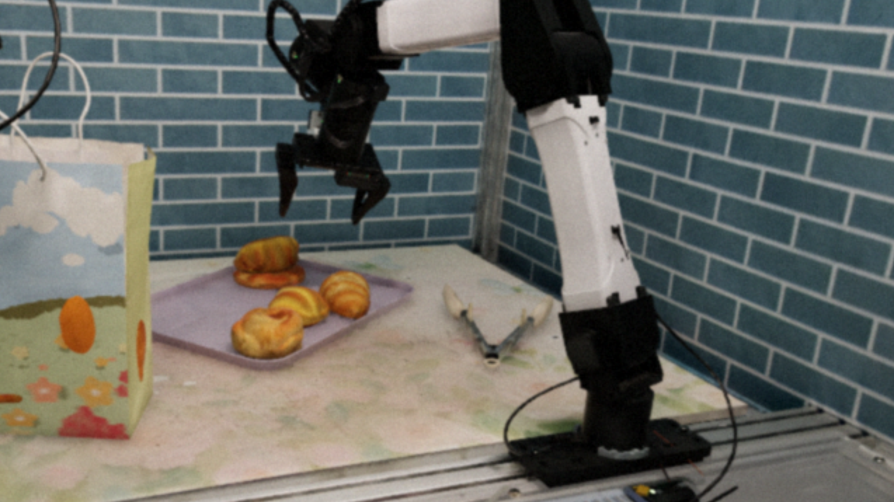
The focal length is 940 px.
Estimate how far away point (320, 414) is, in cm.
98.5
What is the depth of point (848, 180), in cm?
101.0
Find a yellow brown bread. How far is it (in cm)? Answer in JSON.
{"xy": [270, 257], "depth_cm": 134.1}
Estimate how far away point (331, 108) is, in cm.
106.8
